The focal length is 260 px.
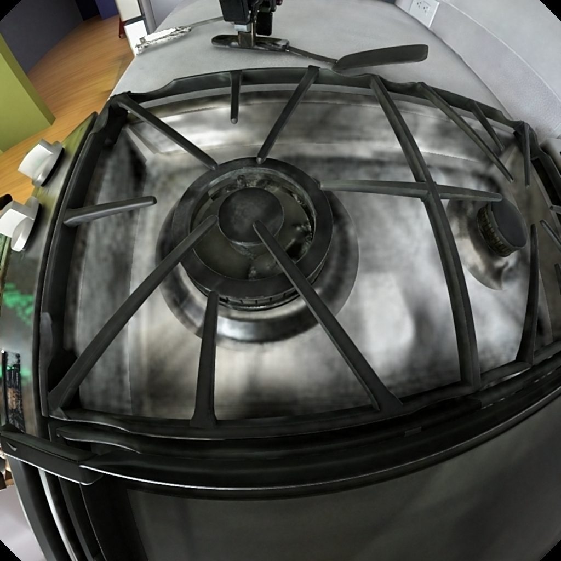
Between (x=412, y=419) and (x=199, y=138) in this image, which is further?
(x=199, y=138)

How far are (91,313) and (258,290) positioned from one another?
128 millimetres

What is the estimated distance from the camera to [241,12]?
17.0 centimetres

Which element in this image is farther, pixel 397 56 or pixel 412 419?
pixel 397 56

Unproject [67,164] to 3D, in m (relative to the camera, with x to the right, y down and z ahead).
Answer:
(-0.184, -0.100, 0.159)

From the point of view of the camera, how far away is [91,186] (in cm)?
17.7

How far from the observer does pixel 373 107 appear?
216 millimetres

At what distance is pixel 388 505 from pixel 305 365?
118mm

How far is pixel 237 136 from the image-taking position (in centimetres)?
23.1

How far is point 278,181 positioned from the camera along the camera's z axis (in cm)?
20.2

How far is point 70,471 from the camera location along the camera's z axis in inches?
2.54

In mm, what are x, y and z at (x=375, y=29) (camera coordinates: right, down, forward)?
(180, -476, 315)

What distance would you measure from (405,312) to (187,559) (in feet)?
0.736

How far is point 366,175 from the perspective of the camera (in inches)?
9.40

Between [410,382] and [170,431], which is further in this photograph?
[410,382]

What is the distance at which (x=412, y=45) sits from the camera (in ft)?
0.659

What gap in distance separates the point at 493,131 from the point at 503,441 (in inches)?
10.72
